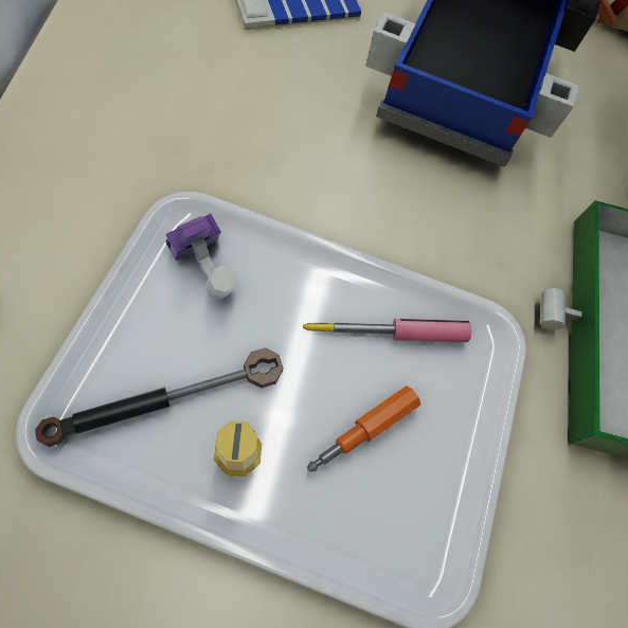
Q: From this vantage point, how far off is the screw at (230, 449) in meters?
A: About 0.249 meters
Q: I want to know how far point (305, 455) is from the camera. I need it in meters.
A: About 0.302 meters
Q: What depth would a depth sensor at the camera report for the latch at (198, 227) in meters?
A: About 0.306 meters
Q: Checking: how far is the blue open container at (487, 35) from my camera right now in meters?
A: About 0.402 meters
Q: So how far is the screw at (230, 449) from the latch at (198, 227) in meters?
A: About 0.131 meters
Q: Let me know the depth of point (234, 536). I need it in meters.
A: About 0.276 meters
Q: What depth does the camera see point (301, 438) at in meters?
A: About 0.306 meters
